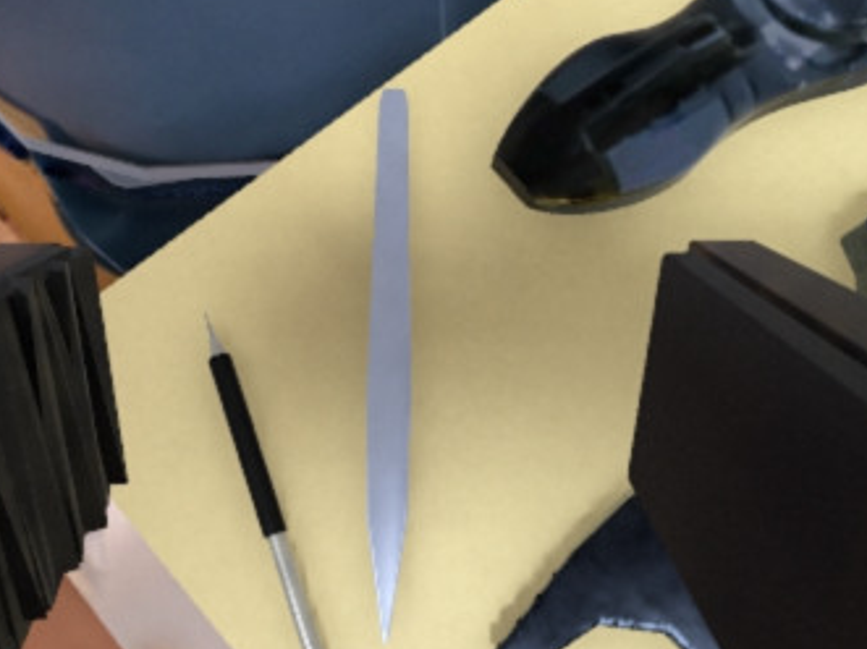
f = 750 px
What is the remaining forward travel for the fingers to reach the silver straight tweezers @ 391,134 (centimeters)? 15.1
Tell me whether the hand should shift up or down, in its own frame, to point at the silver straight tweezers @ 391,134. up
